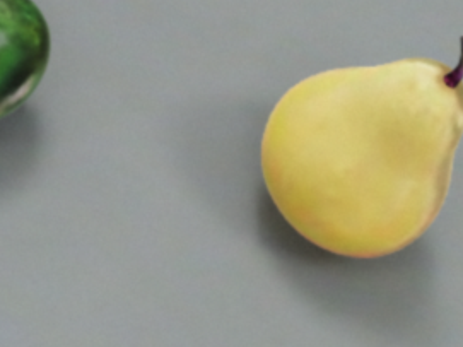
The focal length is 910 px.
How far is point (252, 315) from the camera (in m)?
0.34
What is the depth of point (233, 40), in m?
0.44
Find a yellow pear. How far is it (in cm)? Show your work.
Pixel: (388, 129)
Edges: (266, 187), (462, 134)
Size in pixels = sqrt((462 - 266)^2 + (187 - 134)^2) = 203 px
Real size: about 7.9 cm
Distance = focal length * real size / size in pixels = 910 * 7.9 / 203 = 35.4 cm
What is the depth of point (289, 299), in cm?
35.1
